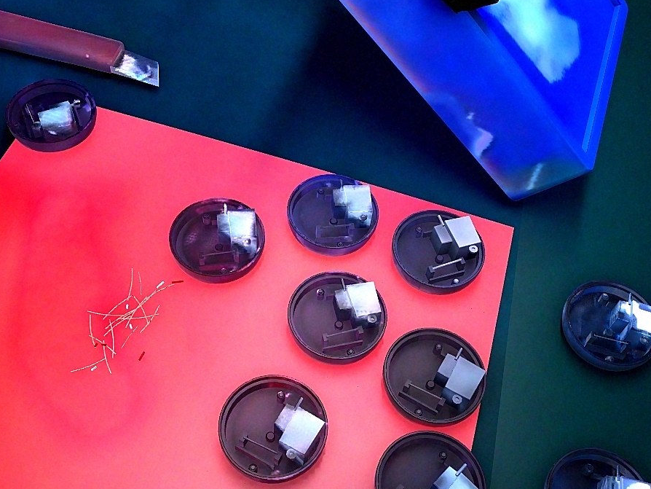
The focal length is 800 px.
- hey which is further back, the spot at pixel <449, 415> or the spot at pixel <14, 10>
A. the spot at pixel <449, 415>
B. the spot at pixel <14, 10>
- B. the spot at pixel <14, 10>
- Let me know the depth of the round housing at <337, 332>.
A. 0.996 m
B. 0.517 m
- B. 0.517 m
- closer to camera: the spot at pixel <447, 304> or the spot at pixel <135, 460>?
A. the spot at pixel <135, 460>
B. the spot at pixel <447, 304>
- A. the spot at pixel <135, 460>
